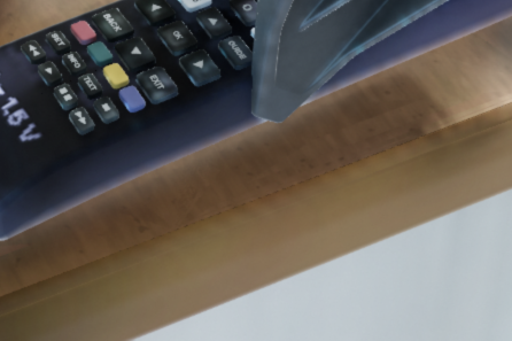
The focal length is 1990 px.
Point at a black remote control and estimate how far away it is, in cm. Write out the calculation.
Position in the image: (169, 93)
Opposite edges: (86, 12), (156, 168)
Size in pixels = sqrt((156 - 86)^2 + (168 - 12)^2) = 171 px
Real size: about 4.5 cm
Depth = focal length * real size / size in pixels = 1990 * 4.5 / 171 = 52.4 cm
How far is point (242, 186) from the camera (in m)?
0.547
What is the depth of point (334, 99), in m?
0.572
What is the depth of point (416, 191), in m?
0.565
